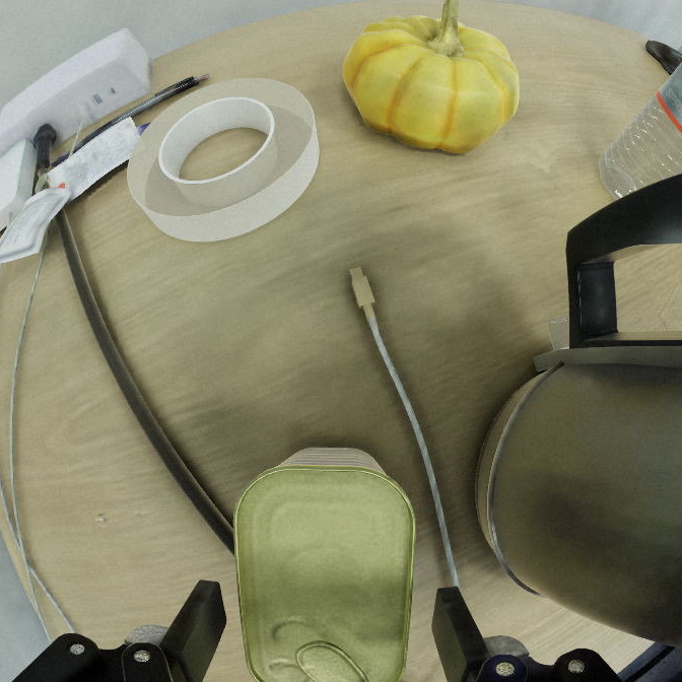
| 3D distance between the yellow fruit near <424, 84> and the tin can near <316, 458> | 20.4 cm. |
| the tin can near <316, 458> z distance from camera | 12.9 cm. |
| direct distance the point at <267, 330>–the clear tape roll near <239, 194> | 7.9 cm. |
| range to the clear tape roll near <239, 194> | 17.9 cm. |
| the point at <645, 207> or the point at <267, 330> farther away | The point at <267, 330>. |
| the yellow fruit near <424, 84> camera range | 16.1 cm. |
